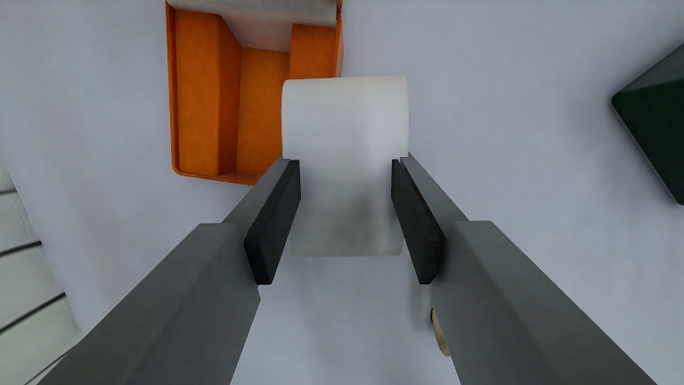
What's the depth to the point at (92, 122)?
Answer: Approximately 18.1 cm
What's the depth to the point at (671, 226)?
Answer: Approximately 17.6 cm
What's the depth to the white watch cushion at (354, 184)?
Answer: Approximately 7.6 cm
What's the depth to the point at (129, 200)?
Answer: Approximately 19.2 cm
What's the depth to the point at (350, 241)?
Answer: Approximately 8.1 cm
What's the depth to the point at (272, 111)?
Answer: Approximately 16.5 cm
